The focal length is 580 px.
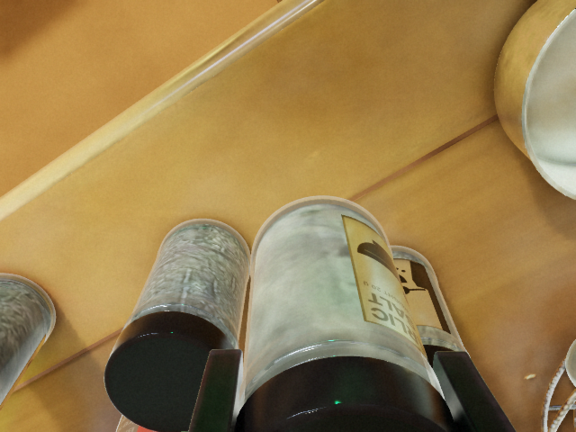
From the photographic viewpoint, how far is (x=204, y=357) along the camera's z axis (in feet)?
0.629

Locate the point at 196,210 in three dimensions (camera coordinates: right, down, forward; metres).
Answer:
(-0.042, -0.003, 0.268)

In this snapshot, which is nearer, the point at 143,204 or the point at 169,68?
the point at 143,204

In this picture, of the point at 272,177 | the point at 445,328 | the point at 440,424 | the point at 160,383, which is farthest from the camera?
the point at 272,177

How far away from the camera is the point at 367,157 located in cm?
25.7

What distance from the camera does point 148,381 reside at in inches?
7.74

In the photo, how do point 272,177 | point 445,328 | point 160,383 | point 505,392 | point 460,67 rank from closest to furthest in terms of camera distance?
point 160,383, point 445,328, point 460,67, point 272,177, point 505,392

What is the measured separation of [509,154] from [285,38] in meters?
0.110

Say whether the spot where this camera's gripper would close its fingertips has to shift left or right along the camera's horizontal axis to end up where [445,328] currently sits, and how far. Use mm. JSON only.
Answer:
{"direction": "right", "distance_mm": 49}

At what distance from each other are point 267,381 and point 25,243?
20.9 centimetres

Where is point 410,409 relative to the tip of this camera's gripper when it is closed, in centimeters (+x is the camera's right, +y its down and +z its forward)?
(1.0, -0.6, -3.5)

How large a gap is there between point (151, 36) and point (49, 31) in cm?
8.4

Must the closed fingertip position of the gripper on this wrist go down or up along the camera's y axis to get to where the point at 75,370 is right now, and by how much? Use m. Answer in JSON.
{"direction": "down", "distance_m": 0.044}

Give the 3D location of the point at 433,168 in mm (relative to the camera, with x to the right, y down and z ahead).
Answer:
(65, -21, 258)

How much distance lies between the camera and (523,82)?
0.207m

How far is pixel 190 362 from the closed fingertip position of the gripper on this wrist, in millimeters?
75

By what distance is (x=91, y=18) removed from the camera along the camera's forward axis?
470mm

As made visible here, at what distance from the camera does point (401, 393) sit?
0.100 metres

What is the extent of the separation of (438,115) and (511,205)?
5.7 centimetres

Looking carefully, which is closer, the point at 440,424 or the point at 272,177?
the point at 440,424

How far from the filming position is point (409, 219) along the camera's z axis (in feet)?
0.883

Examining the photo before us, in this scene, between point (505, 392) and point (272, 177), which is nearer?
point (272, 177)

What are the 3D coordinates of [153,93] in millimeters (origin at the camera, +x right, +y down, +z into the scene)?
(-60, -55, 258)

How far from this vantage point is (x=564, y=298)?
0.940ft

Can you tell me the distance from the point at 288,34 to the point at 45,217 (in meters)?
0.141

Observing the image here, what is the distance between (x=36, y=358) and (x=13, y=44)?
0.964 feet

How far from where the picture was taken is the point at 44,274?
0.284 m
